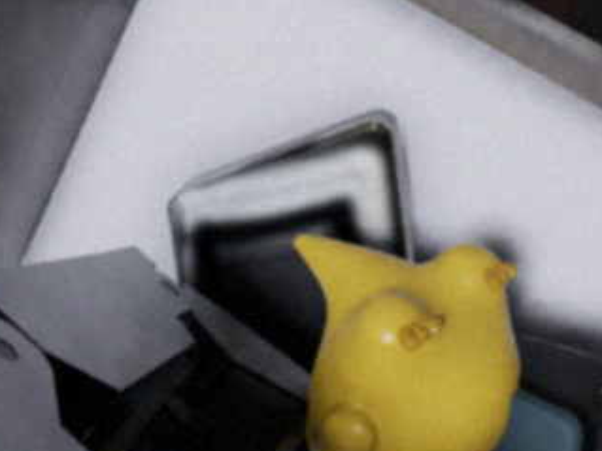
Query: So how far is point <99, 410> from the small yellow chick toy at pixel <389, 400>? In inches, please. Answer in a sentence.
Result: The straight-line distance between point <99, 410> and the small yellow chick toy at pixel <389, 400> is 2.1 inches.
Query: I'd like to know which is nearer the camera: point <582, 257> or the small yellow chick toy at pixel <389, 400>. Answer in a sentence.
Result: Of the two, point <582, 257> and the small yellow chick toy at pixel <389, 400>, the one nearest the camera is the small yellow chick toy at pixel <389, 400>.
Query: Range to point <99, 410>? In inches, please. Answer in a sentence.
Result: The camera sees point <99, 410> at a depth of 5.2 inches.
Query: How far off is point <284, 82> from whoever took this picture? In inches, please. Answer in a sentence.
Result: The camera is separated from point <284, 82> by 8.9 inches.
